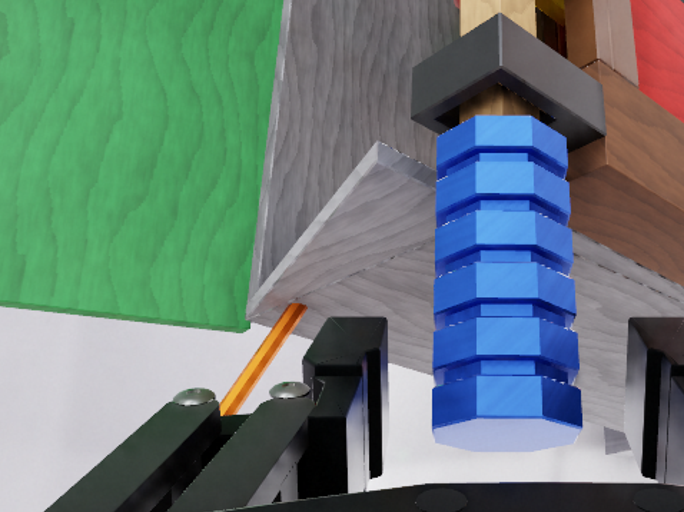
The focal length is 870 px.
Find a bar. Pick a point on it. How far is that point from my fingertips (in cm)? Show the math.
Where the fingertips would meet: at (506, 379), depth ≈ 12.0 cm
Bar: at (491, 404), depth ≈ 10.4 cm
Ahead = object depth − fingertip depth = 10.4 − 12.0 = -1.6 cm
Right of the fingertips ≈ -0.3 cm
Down from the fingertips ≈ 0.0 cm
Straight-line distance = √(ahead² + right² + down²) = √((-1.6)² + (-0.3)² + 0.0²) = 1.6 cm
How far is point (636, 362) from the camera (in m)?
0.114
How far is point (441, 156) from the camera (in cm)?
12.5
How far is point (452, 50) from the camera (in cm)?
13.1
